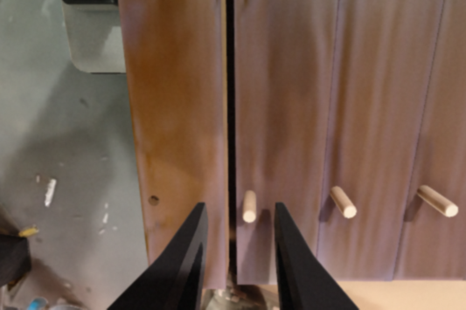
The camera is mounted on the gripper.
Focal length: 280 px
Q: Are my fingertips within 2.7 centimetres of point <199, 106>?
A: no
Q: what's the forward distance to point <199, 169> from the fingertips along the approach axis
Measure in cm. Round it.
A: approx. 2 centimetres
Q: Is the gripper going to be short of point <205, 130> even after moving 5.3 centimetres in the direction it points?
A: no
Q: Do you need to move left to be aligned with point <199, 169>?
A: yes
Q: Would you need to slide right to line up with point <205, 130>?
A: no
